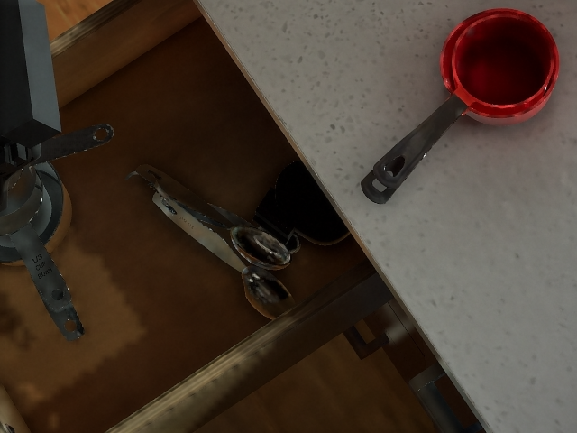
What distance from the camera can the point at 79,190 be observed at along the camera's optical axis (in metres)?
1.211

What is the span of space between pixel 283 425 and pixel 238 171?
0.762m

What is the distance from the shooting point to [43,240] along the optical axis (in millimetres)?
1203

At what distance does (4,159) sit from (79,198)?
0.680 feet

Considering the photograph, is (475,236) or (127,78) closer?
(475,236)

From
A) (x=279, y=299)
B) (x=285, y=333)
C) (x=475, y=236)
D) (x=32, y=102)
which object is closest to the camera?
(x=32, y=102)

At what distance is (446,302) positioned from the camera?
3.302ft

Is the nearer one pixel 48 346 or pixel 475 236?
pixel 475 236

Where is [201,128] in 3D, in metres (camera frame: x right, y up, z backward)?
(-0.064, 0.065, -1.214)

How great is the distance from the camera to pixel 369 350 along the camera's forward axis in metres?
1.619

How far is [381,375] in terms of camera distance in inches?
75.37

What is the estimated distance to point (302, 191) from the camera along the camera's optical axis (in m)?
1.175

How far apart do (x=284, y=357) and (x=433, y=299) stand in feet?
0.543

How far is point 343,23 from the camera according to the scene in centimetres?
105.7

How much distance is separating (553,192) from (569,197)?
0.41 inches

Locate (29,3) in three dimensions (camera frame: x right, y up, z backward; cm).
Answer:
(-15.7, 12.9, -99.1)

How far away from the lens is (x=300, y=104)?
41.20 inches
